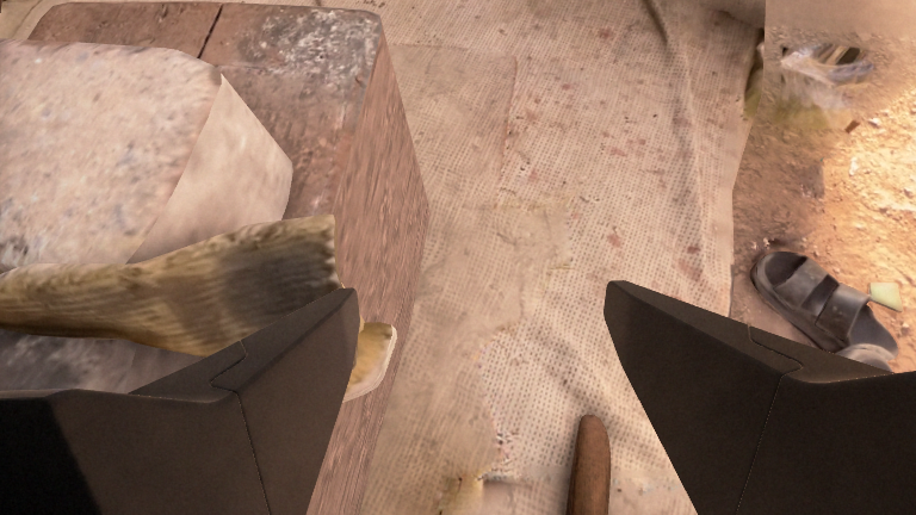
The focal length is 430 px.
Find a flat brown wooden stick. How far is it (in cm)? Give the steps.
Location: (583, 467)
Opposite edges: (572, 464), (610, 468)
Size in the image = √((610 - 572)² + (468 - 464)²) = 38 px
True size ≈ 3.5 cm
Depth = focal length × true size / size in the image = 430 × 3.5 / 38 = 39.6 cm
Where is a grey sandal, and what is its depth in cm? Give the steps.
Location: (809, 285)
Opposite edges: (807, 339), (842, 282)
Size in the image = √((842 - 807)² + (339 - 282)²) = 67 px
True size ≈ 12.8 cm
Depth = focal length × true size / size in the image = 430 × 12.8 / 67 = 82.1 cm
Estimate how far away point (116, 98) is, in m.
0.17
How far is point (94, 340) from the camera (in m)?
0.15
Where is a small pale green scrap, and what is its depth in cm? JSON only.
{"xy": [892, 301], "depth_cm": 83.8}
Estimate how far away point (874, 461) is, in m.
0.05
